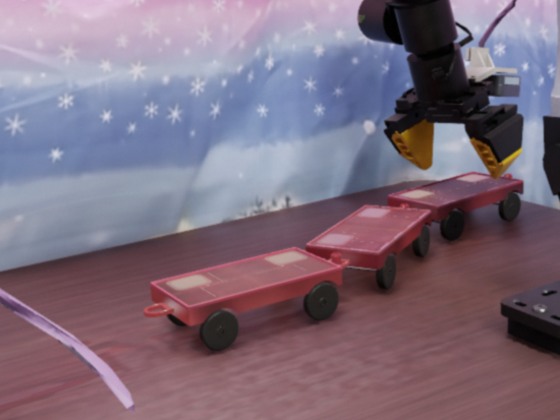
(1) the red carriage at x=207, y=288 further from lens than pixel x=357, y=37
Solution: Nope
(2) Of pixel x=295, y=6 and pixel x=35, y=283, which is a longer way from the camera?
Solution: Pixel x=295, y=6
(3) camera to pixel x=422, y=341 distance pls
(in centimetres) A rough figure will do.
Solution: 70 centimeters
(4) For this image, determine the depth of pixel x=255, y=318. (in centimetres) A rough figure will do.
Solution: 77 centimeters
